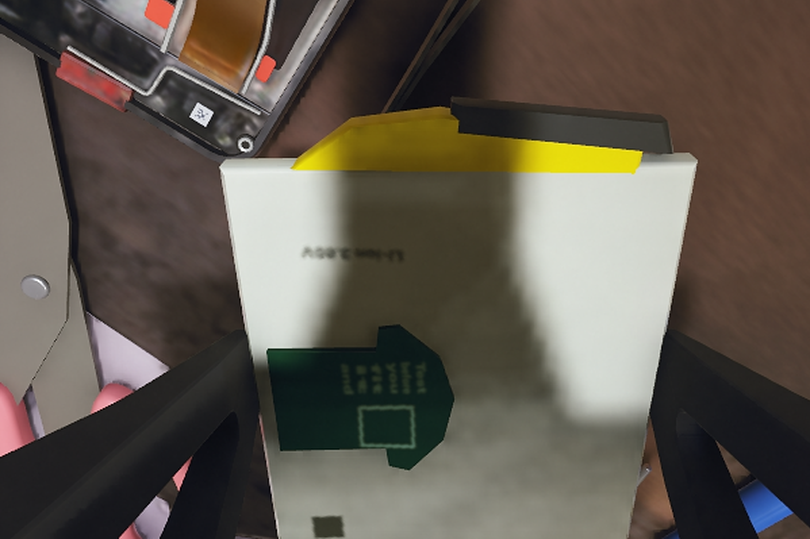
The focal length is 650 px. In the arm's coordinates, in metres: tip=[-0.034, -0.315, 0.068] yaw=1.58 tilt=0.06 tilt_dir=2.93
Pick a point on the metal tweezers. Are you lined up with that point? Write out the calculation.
Metal tweezers: at (410, 79)
Going straight down, the gripper lands at: (445, 227)
Offset right in the image: about -0.008 m
Offset up in the image: about 0.039 m
Image right, in the arm's axes = (cos(yaw), sin(yaw)) = (cos(1.58), sin(1.58)) = (-0.009, 1.000)
Image up, in the arm's axes = (-sin(yaw), cos(yaw)) = (-1.000, -0.009)
Move = offset right * image right + offset up * image up = -0.008 * (-0.009, 1.000) + 0.039 * (-1.000, -0.009) = (-0.039, -0.008) m
New position = tip + move = (-0.034, -0.315) + (-0.039, -0.008) = (-0.073, -0.323) m
Length of the move = sqrt((-0.039)^2 + (-0.008)^2) = 0.040 m
Lined up (within 0.02 m)? 0.040 >= 0.02, so no
